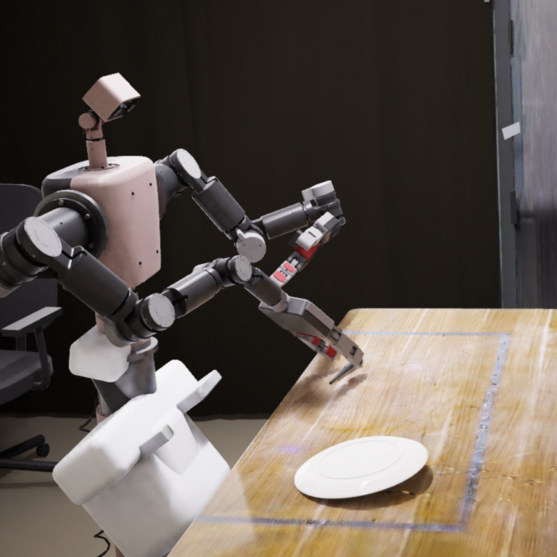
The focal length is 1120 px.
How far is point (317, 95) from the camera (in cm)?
427.6
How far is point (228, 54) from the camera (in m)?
4.30
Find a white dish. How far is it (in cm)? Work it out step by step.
Pixel: (360, 477)
Opposite edges: (294, 480), (427, 453)
Apparent size = √((427 − 294)² + (480 − 453)²) = 136 px
True size ≈ 25.9 cm
Distance from the camera = focal length × true size ÷ apparent size = 1120 × 25.9 ÷ 136 = 213.3 cm
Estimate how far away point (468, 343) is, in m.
2.84
